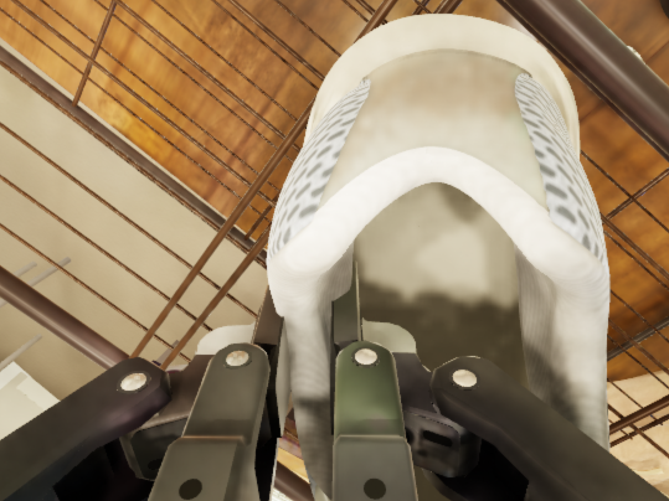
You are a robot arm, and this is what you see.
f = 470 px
> What depth does the camera see the wire shoe rack seen at (646, 101) at?
Around 15.2 centimetres.
> Which of the spot at pixel (521, 164) and the spot at pixel (267, 443) is at the front, depth-wise?
The spot at pixel (521, 164).
> Give me the range from the camera to the spot at pixel (566, 112).
Around 12.1 centimetres.
> Straight-line distance, the spot at pixel (566, 112) to the wire shoe rack seen at (646, 101)?
Around 5.4 centimetres.
> Give me the depth of the spot at pixel (104, 196).
Around 164.3 centimetres.
> distance from camera to the spot at pixel (262, 329)?
Around 10.5 centimetres.
> Which one is closer up, the spot at pixel (61, 491) or the spot at pixel (181, 500)?
The spot at pixel (181, 500).
> How far is the spot at pixel (61, 491) to the spot at pixel (181, 500)?
Around 3.9 centimetres.
